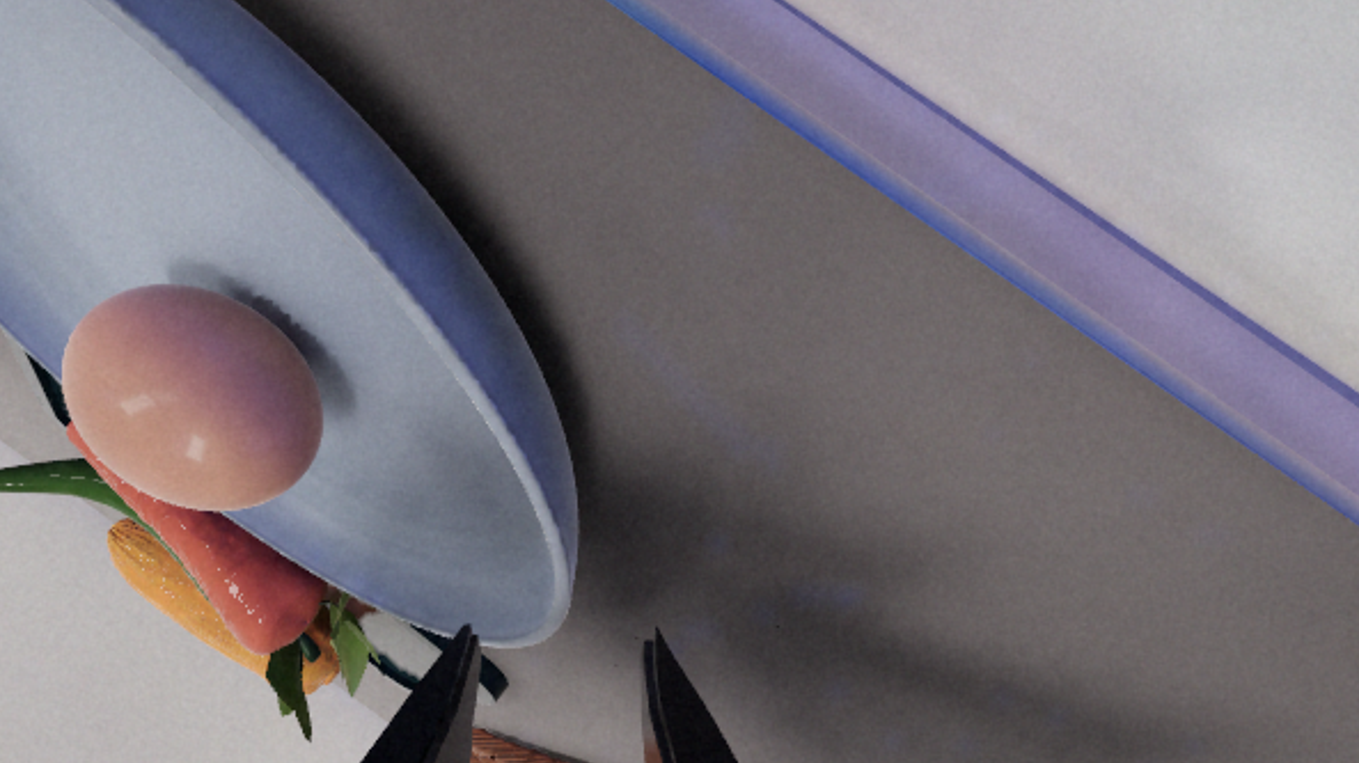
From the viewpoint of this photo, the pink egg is 13.8 cm away.
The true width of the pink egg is 5.3 cm.
